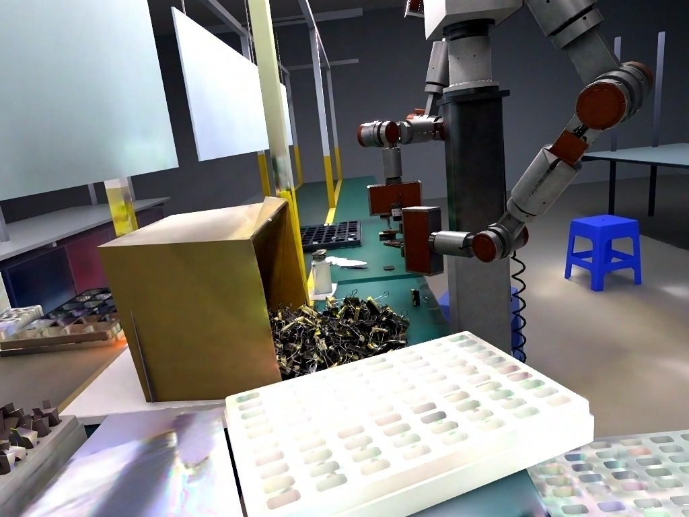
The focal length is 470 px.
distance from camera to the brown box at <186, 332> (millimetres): 830
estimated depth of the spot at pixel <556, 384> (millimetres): 728
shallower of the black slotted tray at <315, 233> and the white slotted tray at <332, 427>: white slotted tray
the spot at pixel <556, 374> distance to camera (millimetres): 2252
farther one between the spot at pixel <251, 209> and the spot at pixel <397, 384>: spot at pixel <251, 209>
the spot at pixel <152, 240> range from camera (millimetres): 816
